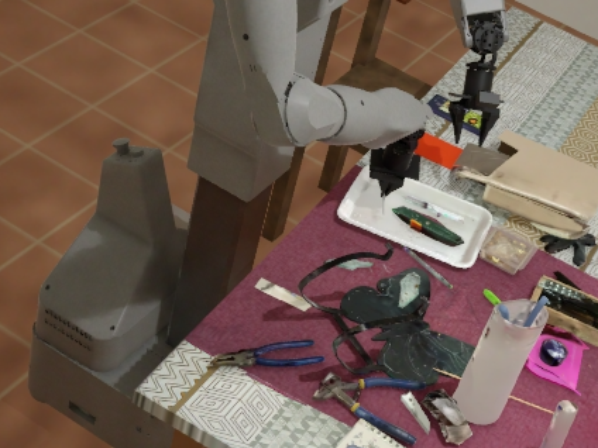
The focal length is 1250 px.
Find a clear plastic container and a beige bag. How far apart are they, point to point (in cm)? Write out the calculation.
Clear plastic container: pixel (508, 268), depth ≈ 254.8 cm
Beige bag: pixel (559, 200), depth ≈ 267.9 cm
Offset in the image plane ≈ 19.1 cm
Depth offset = 267.9 − 254.8 = 13.1 cm
Distance = √(offset in the image plane² + depth offset²) = √(19.1² + 13.1²) = 23.2 cm
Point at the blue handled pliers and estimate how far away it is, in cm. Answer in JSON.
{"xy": [329, 389], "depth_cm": 218.9}
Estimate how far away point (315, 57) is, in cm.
241.6
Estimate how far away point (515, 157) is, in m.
2.78
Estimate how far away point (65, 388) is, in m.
2.83
